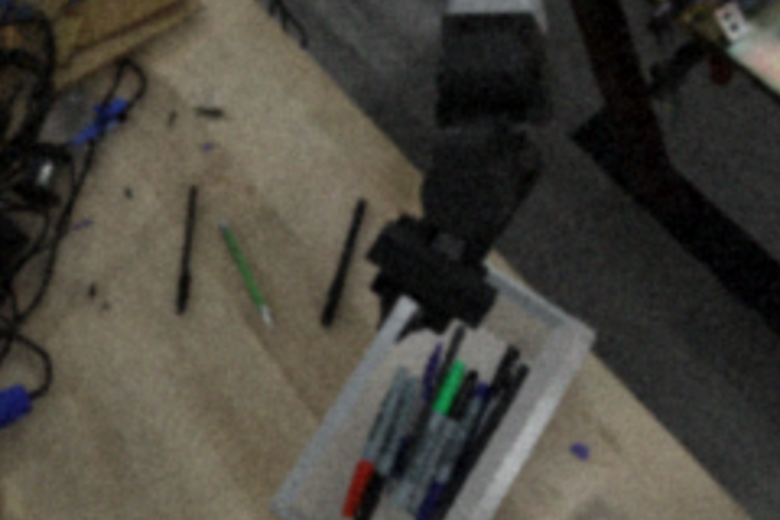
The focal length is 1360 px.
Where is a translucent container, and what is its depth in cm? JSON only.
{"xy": [472, 508], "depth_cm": 104.2}
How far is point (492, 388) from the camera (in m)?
1.172
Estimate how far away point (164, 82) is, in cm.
156.1
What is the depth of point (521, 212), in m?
2.345
